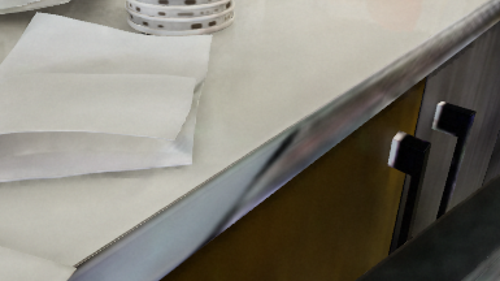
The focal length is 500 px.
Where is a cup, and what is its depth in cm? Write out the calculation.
Pixel: (156, 13)
Endpoints: (128, 12), (232, 10)
Span in the image = √((232 - 128)² + (12 - 10)²) = 104 px
Real span ≈ 8.0 cm
Depth = focal length · real span / span in the image = 500 · 8.0 / 104 = 38.5 cm
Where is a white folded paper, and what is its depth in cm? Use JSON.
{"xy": [142, 117], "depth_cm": 22.0}
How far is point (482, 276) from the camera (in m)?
0.254
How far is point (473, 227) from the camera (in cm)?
34.3
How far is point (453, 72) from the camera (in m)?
0.521
